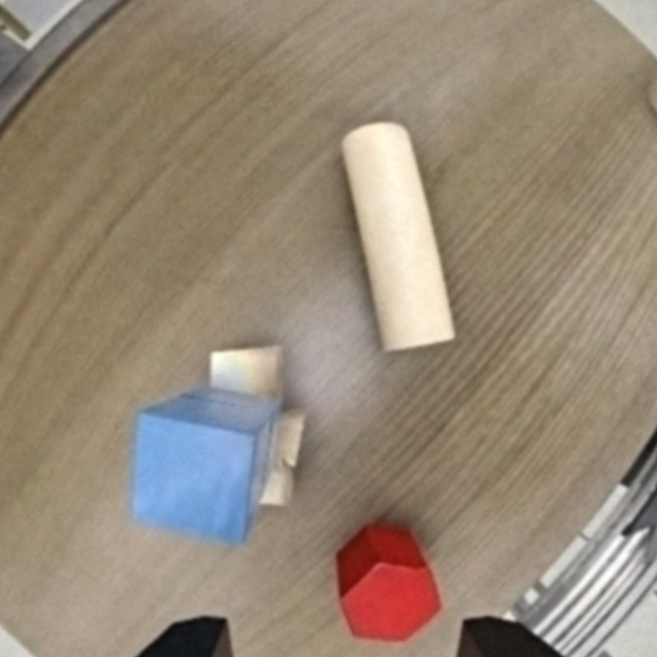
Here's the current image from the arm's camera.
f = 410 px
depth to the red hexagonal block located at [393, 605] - 138 mm
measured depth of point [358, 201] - 167 mm
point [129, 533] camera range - 178 mm
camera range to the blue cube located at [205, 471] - 90 mm
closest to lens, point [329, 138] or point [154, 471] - point [154, 471]
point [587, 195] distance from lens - 192 mm
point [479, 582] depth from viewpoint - 180 mm
